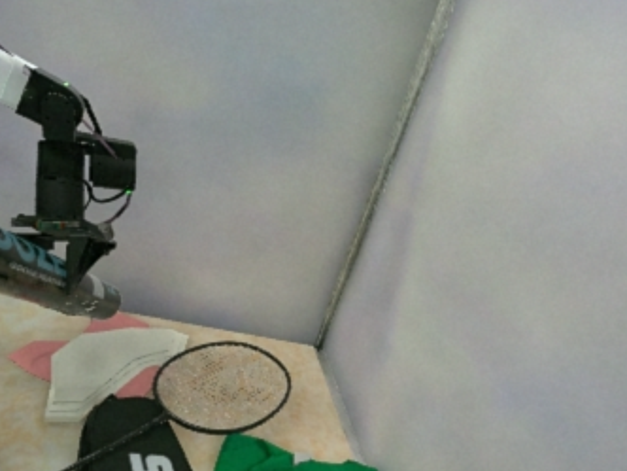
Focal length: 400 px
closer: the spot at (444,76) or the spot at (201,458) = spot at (201,458)
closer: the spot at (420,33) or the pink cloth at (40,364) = pink cloth at (40,364)
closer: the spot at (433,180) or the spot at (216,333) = spot at (433,180)
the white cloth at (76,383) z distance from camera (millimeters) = 574
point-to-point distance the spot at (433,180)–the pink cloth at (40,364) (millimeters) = 707
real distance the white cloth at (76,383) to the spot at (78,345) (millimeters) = 97
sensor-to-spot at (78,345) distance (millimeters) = 654
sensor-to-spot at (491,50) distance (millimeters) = 643
